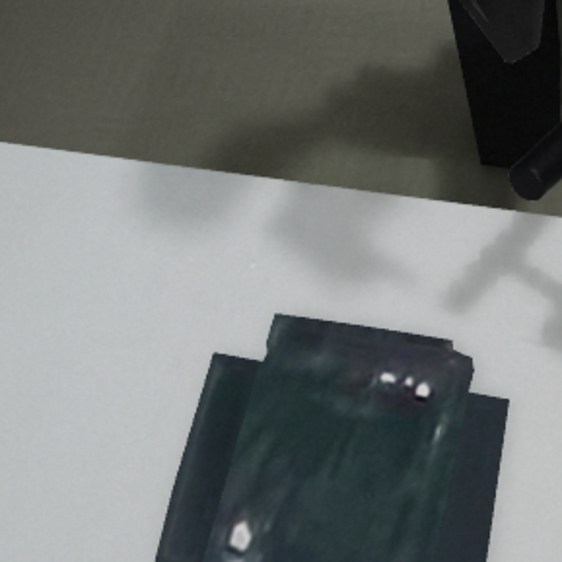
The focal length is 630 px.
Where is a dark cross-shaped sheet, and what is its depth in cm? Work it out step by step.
Position in the image: (290, 527)
Opposite edges: (181, 460), (489, 537)
Apparent span = sqrt((489 - 181)^2 + (537 - 460)^2) = 317 px
Actual span: about 15.0 cm
Depth = focal length * actual span / apparent span = 630 * 15.0 / 317 = 29.8 cm
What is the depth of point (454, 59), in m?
1.245
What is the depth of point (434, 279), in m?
0.306
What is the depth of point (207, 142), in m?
1.342
